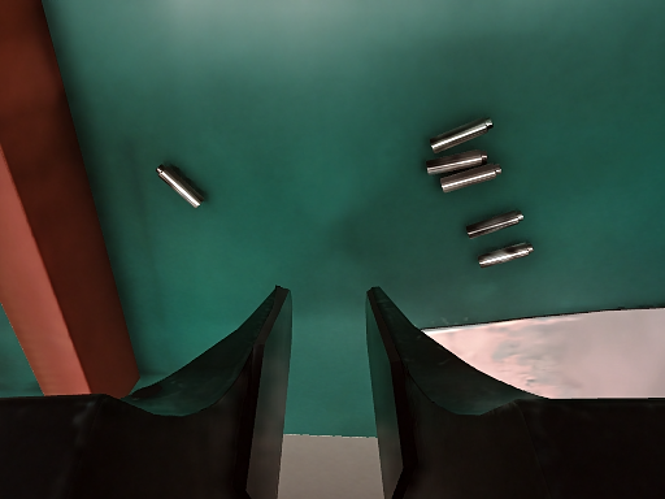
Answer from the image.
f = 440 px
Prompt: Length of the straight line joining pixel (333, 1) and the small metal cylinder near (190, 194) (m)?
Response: 0.089

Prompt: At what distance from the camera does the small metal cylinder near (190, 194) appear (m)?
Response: 0.175

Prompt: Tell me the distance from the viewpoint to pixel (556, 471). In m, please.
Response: 0.031

